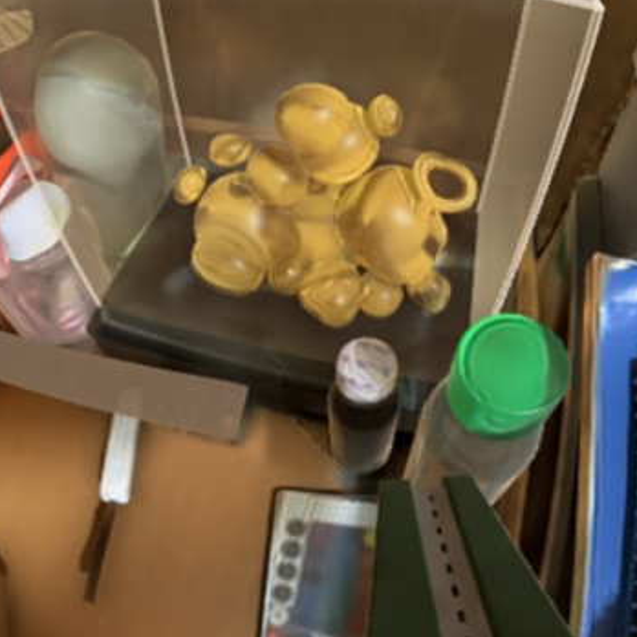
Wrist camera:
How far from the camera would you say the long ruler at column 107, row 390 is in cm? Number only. 24.0
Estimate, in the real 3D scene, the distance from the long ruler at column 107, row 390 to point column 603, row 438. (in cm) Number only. 21.7
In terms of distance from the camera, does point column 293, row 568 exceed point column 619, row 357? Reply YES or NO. YES.
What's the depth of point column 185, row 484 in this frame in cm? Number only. 23.0
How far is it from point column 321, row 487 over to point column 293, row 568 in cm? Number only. 4.1
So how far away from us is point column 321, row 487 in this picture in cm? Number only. 22.8
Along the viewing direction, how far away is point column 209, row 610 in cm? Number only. 19.7
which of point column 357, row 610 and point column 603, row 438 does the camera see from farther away point column 357, row 610
